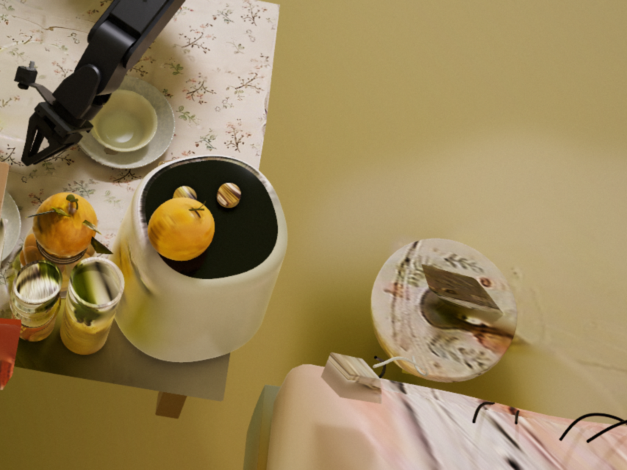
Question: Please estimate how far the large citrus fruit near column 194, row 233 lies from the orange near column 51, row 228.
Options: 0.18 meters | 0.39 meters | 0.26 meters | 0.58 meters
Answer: 0.26 meters

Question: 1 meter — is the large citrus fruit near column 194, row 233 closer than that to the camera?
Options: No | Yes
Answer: No

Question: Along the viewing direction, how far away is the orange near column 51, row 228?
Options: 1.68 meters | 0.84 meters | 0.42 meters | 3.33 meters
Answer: 3.33 meters

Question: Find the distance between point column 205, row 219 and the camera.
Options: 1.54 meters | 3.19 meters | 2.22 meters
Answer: 3.19 meters

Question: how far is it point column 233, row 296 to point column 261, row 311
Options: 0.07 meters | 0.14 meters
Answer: 0.14 meters

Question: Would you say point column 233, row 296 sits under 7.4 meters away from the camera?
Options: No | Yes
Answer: Yes

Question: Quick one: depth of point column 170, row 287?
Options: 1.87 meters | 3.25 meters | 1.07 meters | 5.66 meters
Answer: 3.25 meters

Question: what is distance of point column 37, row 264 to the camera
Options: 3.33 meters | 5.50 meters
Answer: 3.33 meters

